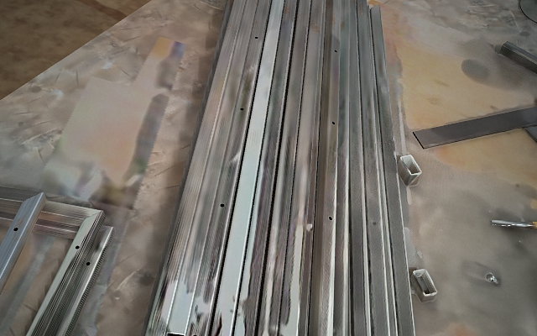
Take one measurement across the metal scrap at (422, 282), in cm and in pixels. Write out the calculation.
True size ≈ 3.1 cm
Edge pixels: (416, 270), (431, 300)
Apparent size = sqrt((431 - 416)^2 + (300 - 270)^2) = 34 px
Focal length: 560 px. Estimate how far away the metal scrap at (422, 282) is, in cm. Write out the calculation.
Depth = focal length * true size / apparent size = 560 * 3.1 / 34 = 51.1 cm
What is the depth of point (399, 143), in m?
0.683
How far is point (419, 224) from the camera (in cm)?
60.5
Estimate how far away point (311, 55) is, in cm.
66.2
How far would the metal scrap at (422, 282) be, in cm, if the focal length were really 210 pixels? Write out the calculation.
Depth = focal length * true size / apparent size = 210 * 3.1 / 34 = 19.1 cm
